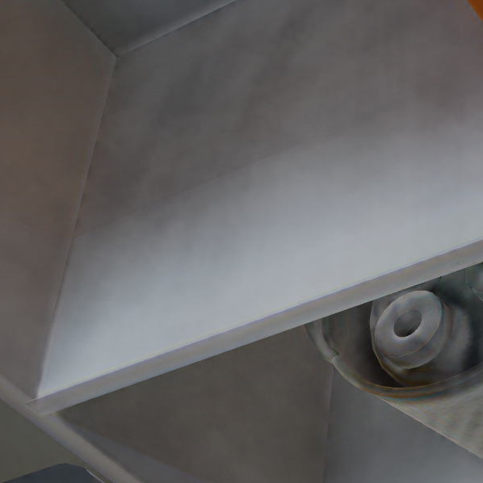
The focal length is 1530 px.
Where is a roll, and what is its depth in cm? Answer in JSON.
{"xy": [396, 325], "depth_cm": 103.8}
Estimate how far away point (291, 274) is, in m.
0.86
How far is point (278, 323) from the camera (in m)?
0.85
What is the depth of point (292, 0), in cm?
103.2
